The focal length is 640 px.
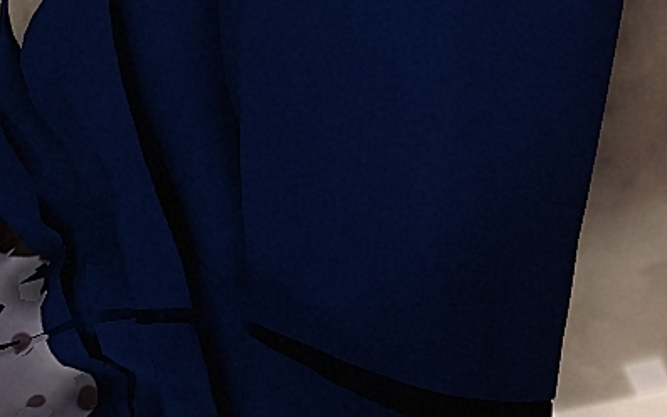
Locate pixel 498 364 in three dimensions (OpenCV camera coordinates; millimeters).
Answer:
(22, 21, 84)

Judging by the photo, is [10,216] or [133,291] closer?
[133,291]

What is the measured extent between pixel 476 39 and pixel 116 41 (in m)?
0.063

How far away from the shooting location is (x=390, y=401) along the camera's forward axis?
93 millimetres

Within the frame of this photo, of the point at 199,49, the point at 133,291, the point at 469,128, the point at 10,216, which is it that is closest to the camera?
the point at 469,128

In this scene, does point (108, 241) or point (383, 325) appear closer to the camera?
point (383, 325)

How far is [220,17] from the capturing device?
10.2cm

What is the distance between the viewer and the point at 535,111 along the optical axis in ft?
0.269

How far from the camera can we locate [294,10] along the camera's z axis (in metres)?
0.090

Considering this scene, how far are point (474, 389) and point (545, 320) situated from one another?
0.014 metres

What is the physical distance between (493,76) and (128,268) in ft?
0.279

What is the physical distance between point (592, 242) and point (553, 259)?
47 millimetres

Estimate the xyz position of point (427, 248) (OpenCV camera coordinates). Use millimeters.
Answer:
(12, 5, 83)

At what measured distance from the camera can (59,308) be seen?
147 mm

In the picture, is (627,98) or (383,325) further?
(627,98)

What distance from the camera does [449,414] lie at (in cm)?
10.7

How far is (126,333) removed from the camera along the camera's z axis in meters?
0.141

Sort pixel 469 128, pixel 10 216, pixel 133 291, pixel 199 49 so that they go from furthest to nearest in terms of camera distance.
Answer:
pixel 10 216 > pixel 133 291 > pixel 199 49 > pixel 469 128

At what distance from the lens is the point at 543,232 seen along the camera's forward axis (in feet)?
0.279

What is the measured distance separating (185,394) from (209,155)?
0.052m

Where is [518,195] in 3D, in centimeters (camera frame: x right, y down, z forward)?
(2.4, -0.2, 8.3)

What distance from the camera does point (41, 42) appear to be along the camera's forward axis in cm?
12.1

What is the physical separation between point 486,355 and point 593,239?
57 mm
